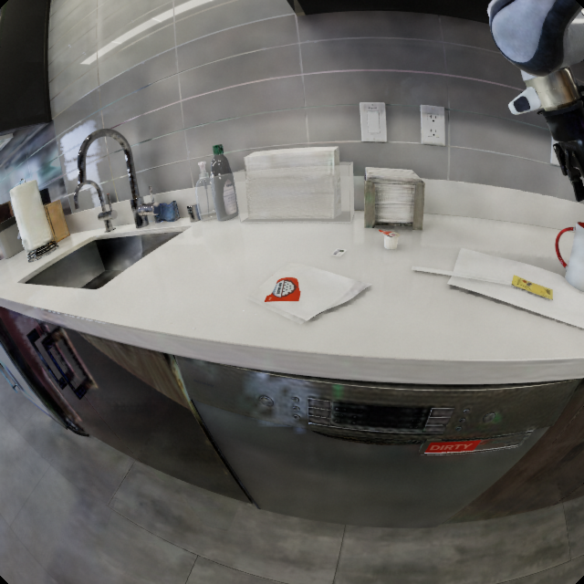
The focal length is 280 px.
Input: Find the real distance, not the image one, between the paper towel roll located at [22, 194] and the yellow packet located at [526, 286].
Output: 154.3 centimetres
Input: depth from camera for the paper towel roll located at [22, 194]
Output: 70.0 centimetres
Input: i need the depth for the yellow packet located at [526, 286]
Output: 34.0 centimetres
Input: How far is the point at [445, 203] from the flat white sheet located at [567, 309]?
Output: 50.1 centimetres
